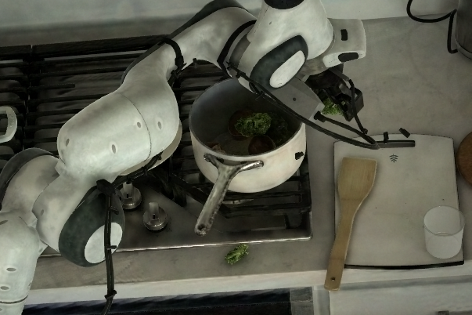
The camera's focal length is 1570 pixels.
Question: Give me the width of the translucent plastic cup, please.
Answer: Roughly 6 cm.

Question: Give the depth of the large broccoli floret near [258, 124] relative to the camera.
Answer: Roughly 276 cm.

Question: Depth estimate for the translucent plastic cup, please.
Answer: Roughly 260 cm.

